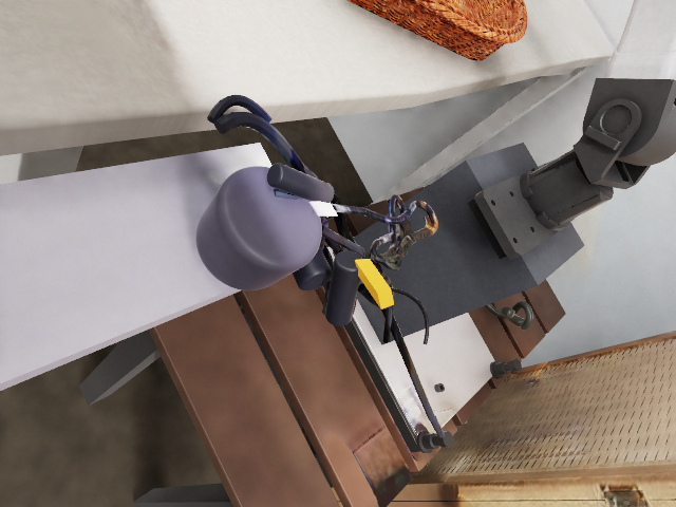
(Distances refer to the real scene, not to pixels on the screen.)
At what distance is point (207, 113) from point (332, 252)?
13.86 inches

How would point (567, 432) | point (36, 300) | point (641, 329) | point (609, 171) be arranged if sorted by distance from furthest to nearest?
point (641, 329), point (567, 432), point (609, 171), point (36, 300)

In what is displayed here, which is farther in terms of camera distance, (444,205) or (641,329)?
(641,329)

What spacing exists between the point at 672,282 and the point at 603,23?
59.0cm

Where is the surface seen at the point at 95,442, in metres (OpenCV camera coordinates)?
(-0.448, 0.348, 0.872)

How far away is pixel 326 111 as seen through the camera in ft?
1.295

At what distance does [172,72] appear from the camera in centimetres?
29.5

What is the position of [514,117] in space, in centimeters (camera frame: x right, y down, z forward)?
(41.0, -31.5, 109.4)

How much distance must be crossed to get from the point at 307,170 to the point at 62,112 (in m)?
0.139

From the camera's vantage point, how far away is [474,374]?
0.707 meters

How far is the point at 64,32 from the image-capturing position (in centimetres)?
26.2

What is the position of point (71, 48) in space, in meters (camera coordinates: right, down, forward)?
(-0.147, -0.113, 0.260)

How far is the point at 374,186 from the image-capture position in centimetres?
157.0

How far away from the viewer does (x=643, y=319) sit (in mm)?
1126

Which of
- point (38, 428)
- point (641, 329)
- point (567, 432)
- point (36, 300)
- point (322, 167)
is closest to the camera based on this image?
point (36, 300)

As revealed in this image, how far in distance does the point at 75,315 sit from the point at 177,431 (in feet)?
2.682

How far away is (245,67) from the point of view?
1.097ft

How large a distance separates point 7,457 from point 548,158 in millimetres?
1277

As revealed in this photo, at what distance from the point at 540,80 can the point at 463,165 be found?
710mm

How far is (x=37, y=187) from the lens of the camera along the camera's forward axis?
0.251 m

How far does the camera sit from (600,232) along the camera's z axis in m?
1.136

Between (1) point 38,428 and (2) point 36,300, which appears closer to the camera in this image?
(2) point 36,300

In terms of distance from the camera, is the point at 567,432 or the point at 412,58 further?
the point at 567,432
